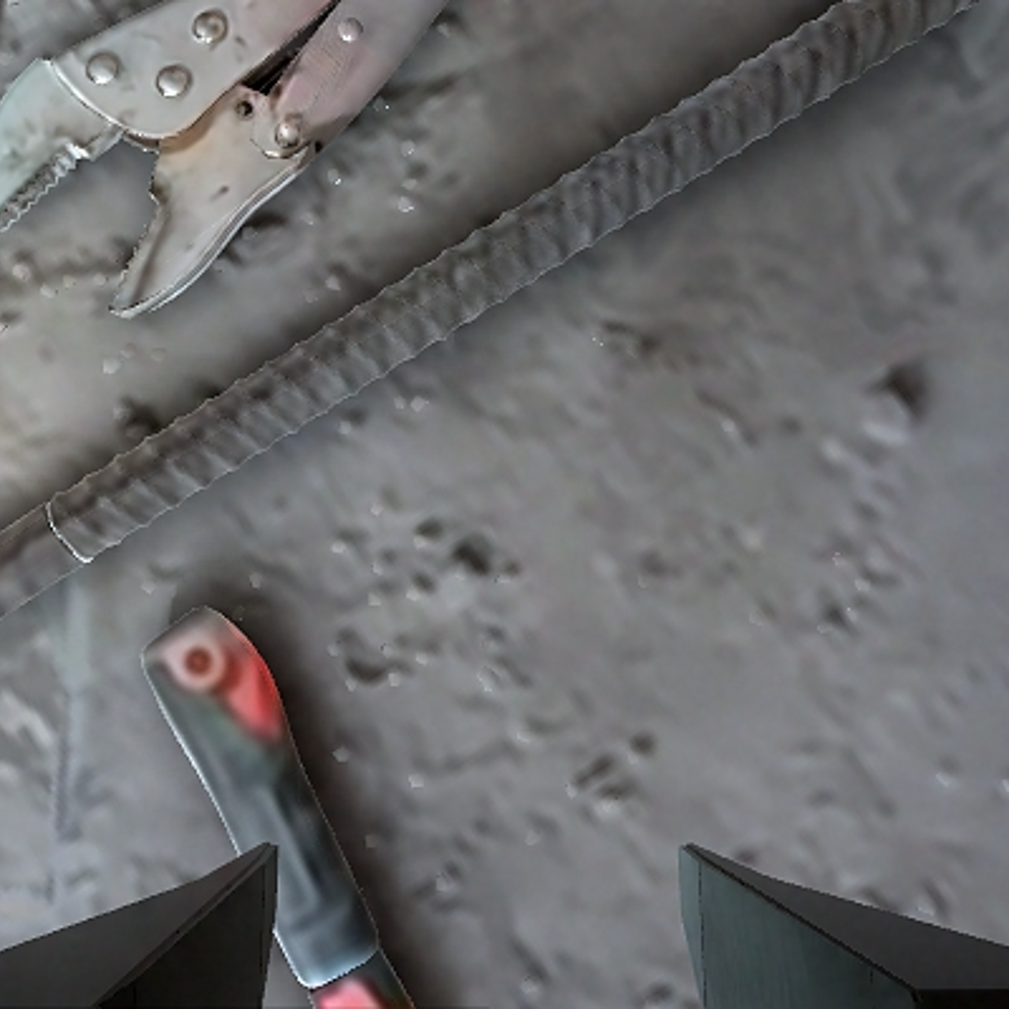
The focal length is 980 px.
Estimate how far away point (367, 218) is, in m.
0.266
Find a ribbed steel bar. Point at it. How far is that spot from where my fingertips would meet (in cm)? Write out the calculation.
Where the fingertips would meet: at (480, 929), depth ≈ 16.6 cm
Ribbed steel bar: at (150, 493), depth ≈ 24.3 cm
Ahead = object depth − fingertip depth = 24.3 − 16.6 = 7.7 cm
Right of the fingertips ≈ -7.9 cm
Down from the fingertips ≈ -7.5 cm
Straight-line distance = √(ahead² + right² + down²) = √(7.7² + (-7.9)² + (-7.5)²) = 13.3 cm
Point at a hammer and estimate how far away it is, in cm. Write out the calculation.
Position in the image: (334, 919)
Edges: (234, 843), (317, 801)
Apparent size = √((317 − 234)² + (843 − 801)²) = 93 px
Physical size ≈ 2.2 cm
Depth = focal length × physical size ÷ apparent size = 980 × 2.2 ÷ 93 = 23.2 cm
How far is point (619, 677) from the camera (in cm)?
25.6
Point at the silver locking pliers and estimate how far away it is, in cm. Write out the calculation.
Position in the image: (145, 94)
Edges: (122, 20), (288, 183)
Apparent size = √((288 − 122)² + (183 − 20)²) = 233 px
Physical size ≈ 6.0 cm
Depth = focal length × physical size ÷ apparent size = 980 × 6.0 ÷ 233 = 25.2 cm
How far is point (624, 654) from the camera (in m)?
0.256
